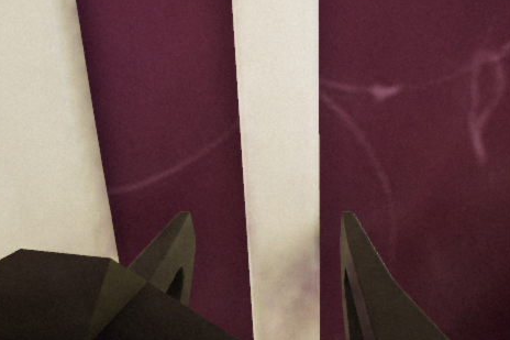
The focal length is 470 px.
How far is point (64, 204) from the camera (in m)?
0.138
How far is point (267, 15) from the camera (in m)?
0.112
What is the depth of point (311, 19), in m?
0.114
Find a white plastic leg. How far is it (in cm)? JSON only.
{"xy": [285, 322], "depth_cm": 14.3}
